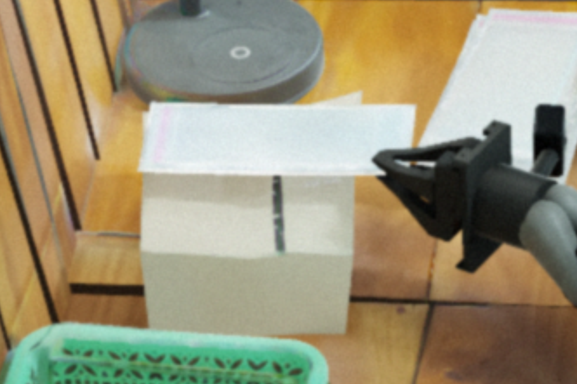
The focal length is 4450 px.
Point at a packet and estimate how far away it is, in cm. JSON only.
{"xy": [186, 132], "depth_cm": 341.5}
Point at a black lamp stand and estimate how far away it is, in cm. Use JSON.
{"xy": [242, 54], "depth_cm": 364.1}
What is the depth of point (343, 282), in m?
3.347
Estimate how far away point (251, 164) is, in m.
3.377
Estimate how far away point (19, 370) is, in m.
3.229
